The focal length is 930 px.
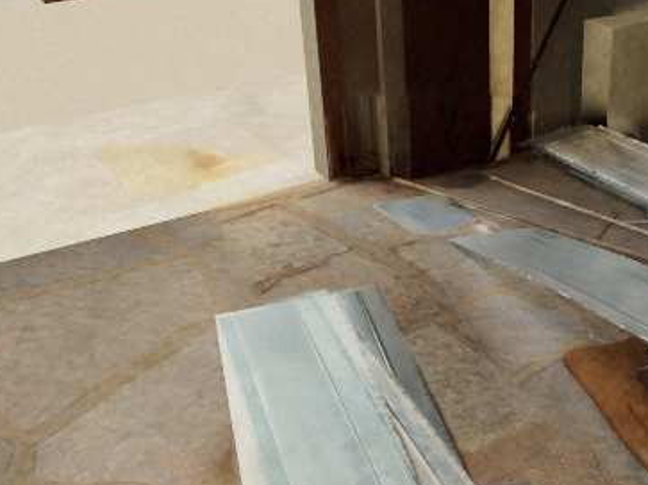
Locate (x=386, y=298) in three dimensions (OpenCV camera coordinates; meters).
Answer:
(0.161, 0.145, 2.400)

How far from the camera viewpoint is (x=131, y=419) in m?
2.025

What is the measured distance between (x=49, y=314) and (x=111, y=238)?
0.456 metres

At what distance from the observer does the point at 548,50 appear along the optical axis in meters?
3.099

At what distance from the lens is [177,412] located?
2.034m

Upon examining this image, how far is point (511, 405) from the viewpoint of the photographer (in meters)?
1.957

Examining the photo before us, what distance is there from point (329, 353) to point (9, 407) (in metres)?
0.732

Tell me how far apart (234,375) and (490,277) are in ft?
2.461

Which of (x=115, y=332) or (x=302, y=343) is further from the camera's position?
(x=115, y=332)

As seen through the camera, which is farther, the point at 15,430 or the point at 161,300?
the point at 161,300

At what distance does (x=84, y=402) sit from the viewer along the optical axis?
210.0 centimetres

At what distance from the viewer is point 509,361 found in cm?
210.3

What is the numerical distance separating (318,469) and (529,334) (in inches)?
26.35

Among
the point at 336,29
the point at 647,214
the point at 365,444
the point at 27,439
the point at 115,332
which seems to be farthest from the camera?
the point at 336,29

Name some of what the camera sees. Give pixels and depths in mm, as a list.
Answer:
- large metal panel [540,257]: 2322 mm
- flat metal panel [431,207]: 2870 mm
- long metal panel [441,475]: 1756 mm

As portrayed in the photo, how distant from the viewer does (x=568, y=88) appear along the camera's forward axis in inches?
125.95

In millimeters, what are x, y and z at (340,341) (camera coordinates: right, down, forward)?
(38, 234, 2199)

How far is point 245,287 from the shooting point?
251.5cm
